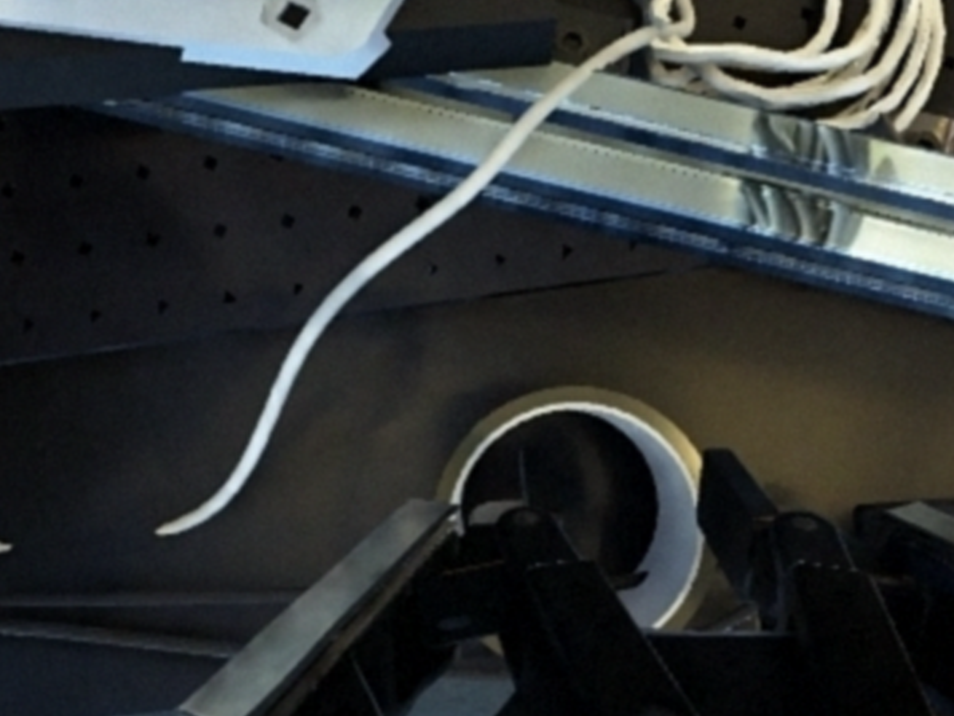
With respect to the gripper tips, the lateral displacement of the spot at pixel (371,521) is 3.3 in to the left.
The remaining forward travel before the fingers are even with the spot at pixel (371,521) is 2.4 in.
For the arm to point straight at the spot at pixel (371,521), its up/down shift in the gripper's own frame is 1.9 in down.
